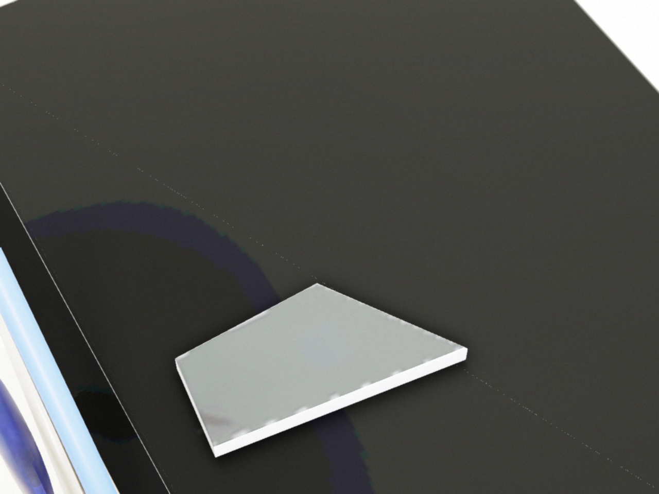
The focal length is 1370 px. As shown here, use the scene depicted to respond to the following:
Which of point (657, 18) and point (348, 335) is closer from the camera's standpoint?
point (348, 335)

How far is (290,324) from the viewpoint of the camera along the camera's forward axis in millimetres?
378

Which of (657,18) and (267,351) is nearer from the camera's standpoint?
(267,351)

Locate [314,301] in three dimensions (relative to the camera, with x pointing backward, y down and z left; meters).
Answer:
(-0.382, 0.015, 0.004)

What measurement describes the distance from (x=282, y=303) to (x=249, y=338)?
0.014 m

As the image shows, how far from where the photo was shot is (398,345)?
1.228 ft

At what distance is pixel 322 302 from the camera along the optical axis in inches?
15.02

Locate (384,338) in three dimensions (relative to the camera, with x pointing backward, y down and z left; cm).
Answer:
(-37.5, 2.5, -1.5)

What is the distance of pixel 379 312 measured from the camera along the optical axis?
380mm

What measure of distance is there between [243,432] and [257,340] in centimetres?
2.8

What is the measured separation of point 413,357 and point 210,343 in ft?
0.182

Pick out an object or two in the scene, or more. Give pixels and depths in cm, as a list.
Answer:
- flat trapezoidal slab (233, 386): 36.7 cm

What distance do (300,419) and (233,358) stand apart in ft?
0.081

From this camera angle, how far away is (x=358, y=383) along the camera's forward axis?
368mm

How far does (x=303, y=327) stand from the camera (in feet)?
1.238

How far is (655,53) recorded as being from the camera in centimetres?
114.6

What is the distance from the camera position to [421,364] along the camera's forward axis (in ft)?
1.218
